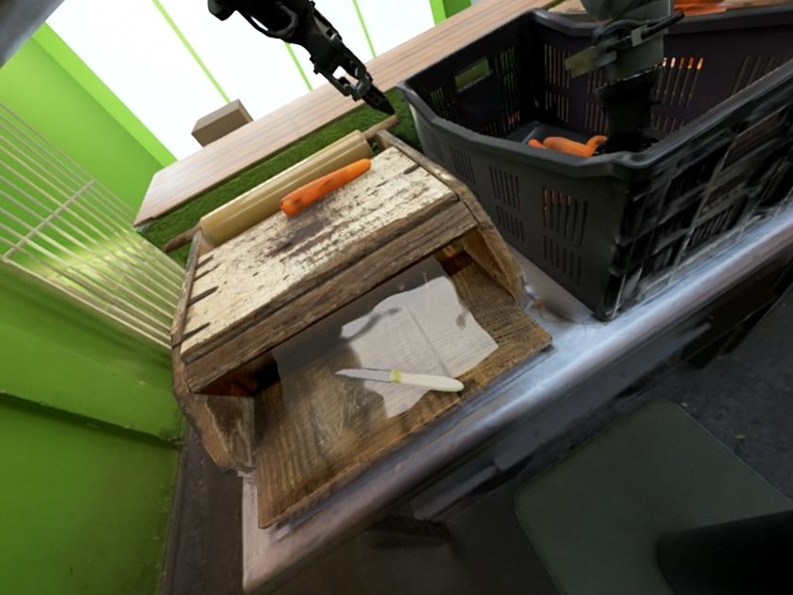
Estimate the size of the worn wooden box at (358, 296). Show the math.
True span ~ 49.3 cm
Opposite edges: (182, 412), (486, 214)
Span in pixels = sqrt((486 - 182)**2 + (412 - 214)**2) = 363 px
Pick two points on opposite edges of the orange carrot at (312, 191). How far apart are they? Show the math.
True span ~ 18.5 cm
Opposite edges: (282, 210), (368, 159)
Span in pixels = sqrt((368 - 282)**2 + (210 - 159)**2) = 100 px
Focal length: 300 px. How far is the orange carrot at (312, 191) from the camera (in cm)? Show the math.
Distance = focal length * true span / span in pixels = 300 * 18.5 / 100 = 55.5 cm
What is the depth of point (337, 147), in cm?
69.4
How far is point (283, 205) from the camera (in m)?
0.557
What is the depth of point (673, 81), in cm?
51.5
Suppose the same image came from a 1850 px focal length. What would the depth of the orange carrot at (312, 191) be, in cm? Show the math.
Distance = focal length * true span / span in pixels = 1850 * 18.5 / 100 = 342.2 cm
